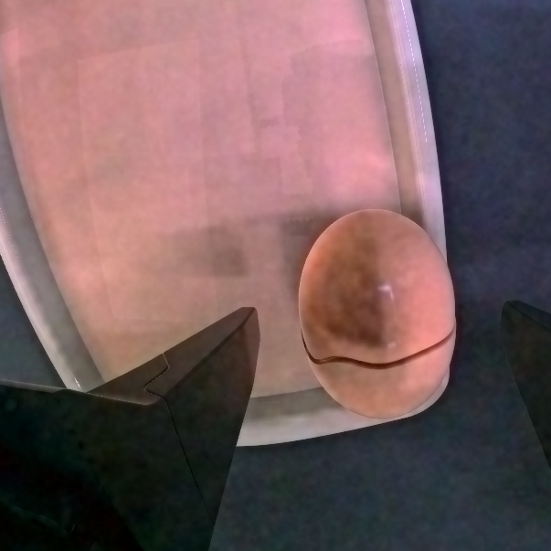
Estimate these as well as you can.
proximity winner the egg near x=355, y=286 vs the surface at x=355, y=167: the egg near x=355, y=286
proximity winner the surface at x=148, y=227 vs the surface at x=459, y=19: the surface at x=459, y=19
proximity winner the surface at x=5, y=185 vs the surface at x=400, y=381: the surface at x=400, y=381
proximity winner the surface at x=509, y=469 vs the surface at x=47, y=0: the surface at x=47, y=0
